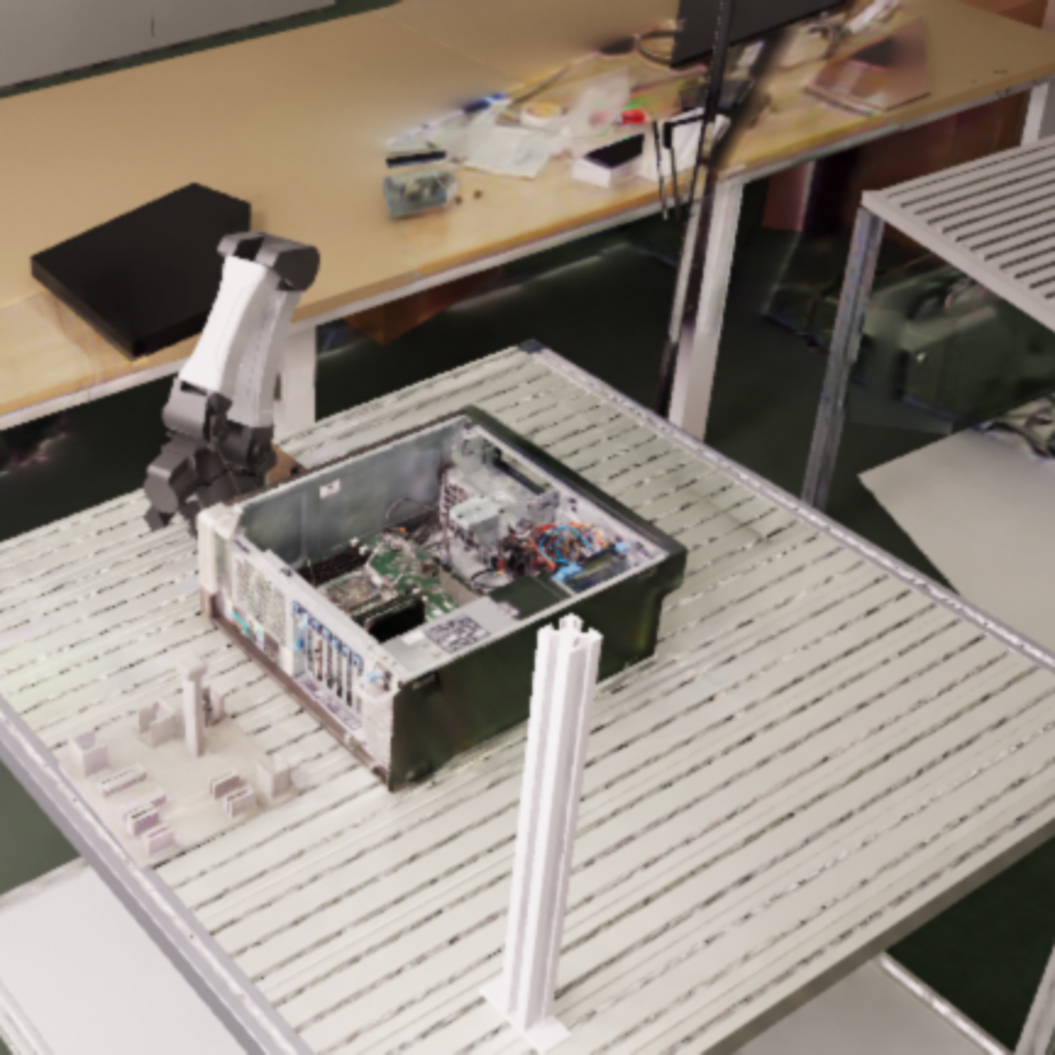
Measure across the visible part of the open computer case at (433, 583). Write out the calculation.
True size ≈ 50.6 cm
Endpoints: (261, 670), (610, 495)
Size in pixels = √((610 - 261)² + (670 - 495)²) = 390 px
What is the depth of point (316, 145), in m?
3.829
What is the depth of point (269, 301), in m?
2.419
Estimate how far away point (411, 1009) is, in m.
1.850
